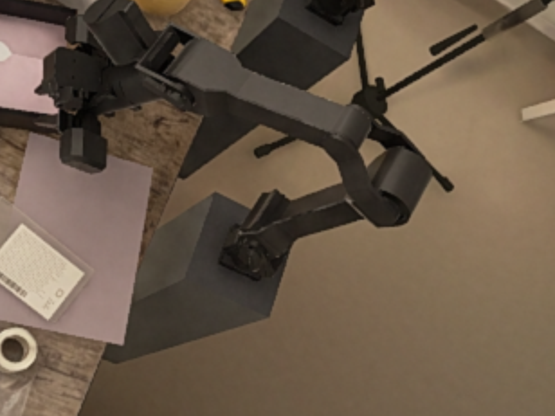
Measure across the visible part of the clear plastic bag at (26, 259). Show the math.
Real size ≈ 8.9 cm
Edges: (5, 286), (48, 232)
Apparent size = √((48 - 5)² + (286 - 232)²) = 69 px
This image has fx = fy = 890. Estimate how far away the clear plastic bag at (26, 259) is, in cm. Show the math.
Distance = focal length · real size / apparent size = 890 · 8.9 / 69 = 114.8 cm
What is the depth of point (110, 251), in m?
1.195
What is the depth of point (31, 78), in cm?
118.8
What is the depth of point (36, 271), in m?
1.137
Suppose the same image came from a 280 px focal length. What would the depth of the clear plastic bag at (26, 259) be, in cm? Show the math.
Distance = focal length · real size / apparent size = 280 · 8.9 / 69 = 36.1 cm
